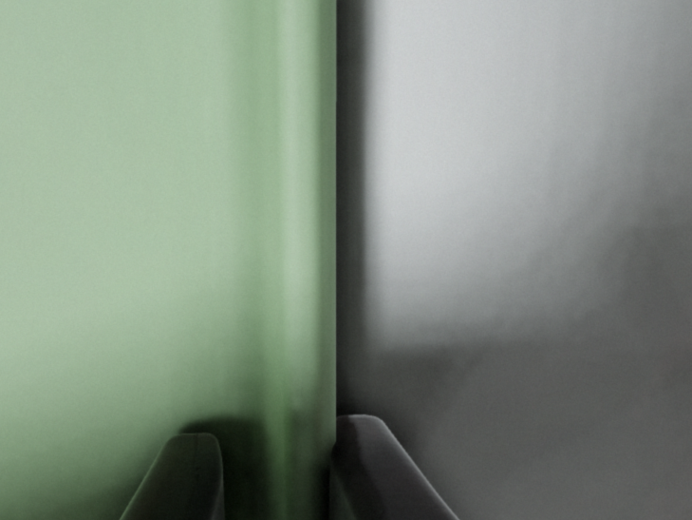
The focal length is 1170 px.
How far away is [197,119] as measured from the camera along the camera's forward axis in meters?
0.10

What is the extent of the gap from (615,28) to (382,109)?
22mm

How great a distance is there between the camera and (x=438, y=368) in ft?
0.40

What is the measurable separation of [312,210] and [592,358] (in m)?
0.04

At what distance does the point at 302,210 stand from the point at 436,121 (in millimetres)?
21

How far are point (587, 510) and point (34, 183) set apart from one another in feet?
0.23

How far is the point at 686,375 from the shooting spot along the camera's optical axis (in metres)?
0.12

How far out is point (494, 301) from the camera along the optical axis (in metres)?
0.12

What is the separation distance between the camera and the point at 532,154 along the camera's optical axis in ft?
0.37

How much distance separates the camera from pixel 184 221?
109 millimetres

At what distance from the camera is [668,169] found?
114mm

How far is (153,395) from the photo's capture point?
0.382 feet

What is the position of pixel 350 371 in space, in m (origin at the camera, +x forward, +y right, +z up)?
(0.120, 0.000, -0.011)

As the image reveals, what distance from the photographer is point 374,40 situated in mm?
106

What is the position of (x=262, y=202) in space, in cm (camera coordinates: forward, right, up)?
(10.3, -0.7, 0.5)

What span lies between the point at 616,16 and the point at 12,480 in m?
0.07

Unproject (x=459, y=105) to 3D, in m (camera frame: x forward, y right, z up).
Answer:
(0.109, 0.010, 0.014)

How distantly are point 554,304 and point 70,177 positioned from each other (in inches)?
1.94
